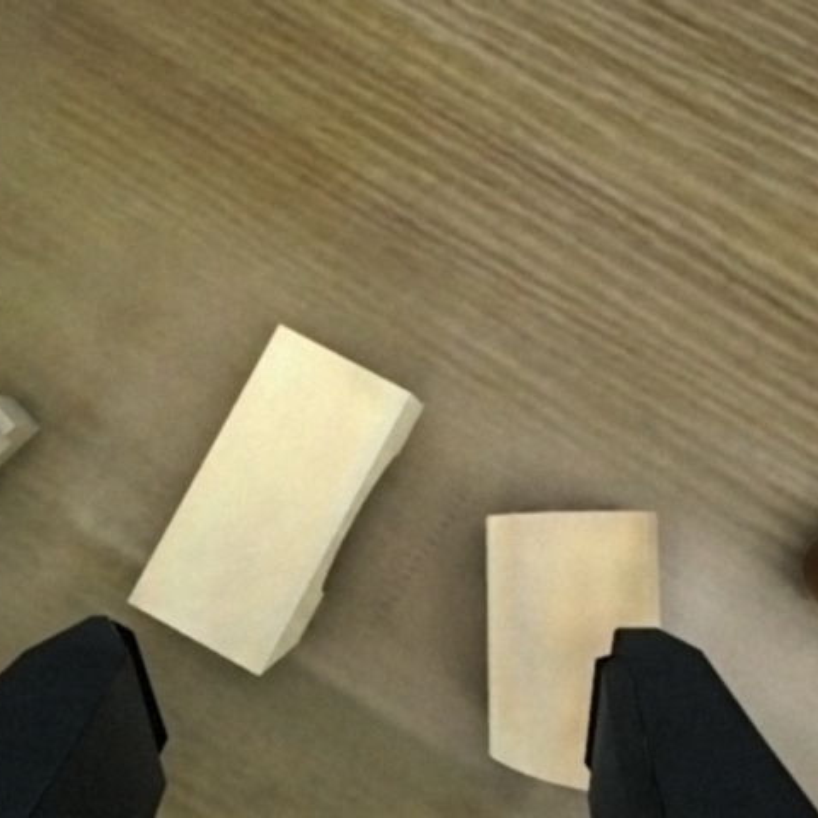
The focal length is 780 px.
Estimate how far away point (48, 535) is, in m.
0.177
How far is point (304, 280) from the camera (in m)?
0.180
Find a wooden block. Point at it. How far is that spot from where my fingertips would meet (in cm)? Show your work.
Where the fingertips would meet: pixel (375, 687), depth ≈ 9.2 cm
Wooden block: pixel (242, 595), depth ≈ 14.6 cm
Ahead = object depth - fingertip depth = 14.6 - 9.2 = 5.4 cm
Right of the fingertips ≈ -3.1 cm
Down from the fingertips ≈ 0.2 cm
Distance = √(ahead² + right² + down²) = √(5.4² + (-3.1)² + 0.2²) = 6.2 cm
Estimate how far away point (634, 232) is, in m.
0.178
